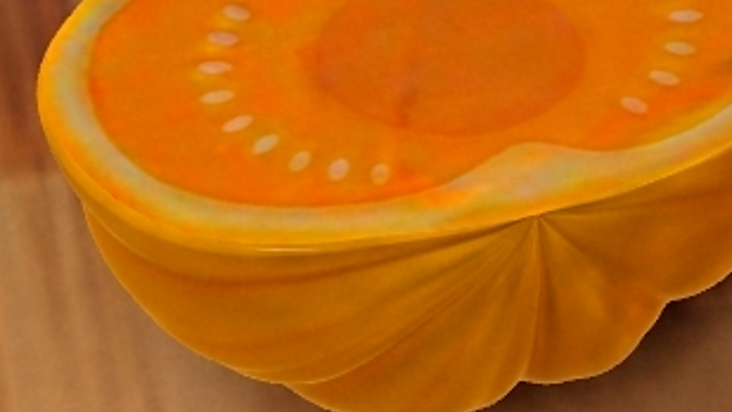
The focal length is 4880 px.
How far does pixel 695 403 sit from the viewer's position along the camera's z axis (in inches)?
15.20

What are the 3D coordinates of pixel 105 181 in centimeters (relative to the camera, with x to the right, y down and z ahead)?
(-1.9, -0.2, 36.1)

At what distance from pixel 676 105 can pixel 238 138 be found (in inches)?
1.29

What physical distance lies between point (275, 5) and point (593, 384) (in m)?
0.040

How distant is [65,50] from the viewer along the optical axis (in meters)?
0.375

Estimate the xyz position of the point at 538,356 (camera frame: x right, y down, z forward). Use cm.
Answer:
(1.3, 1.1, 36.6)

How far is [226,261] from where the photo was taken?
35.4 cm

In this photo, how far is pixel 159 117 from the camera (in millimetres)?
366

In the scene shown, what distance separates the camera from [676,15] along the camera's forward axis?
37.1cm

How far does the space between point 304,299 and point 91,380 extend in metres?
0.039

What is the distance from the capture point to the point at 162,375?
15.36 inches

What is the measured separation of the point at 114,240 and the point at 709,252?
0.045m

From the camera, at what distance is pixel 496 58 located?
14.51 inches

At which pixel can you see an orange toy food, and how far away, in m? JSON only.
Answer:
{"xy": [536, 152], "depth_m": 0.358}

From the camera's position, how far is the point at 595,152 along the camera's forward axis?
358 millimetres
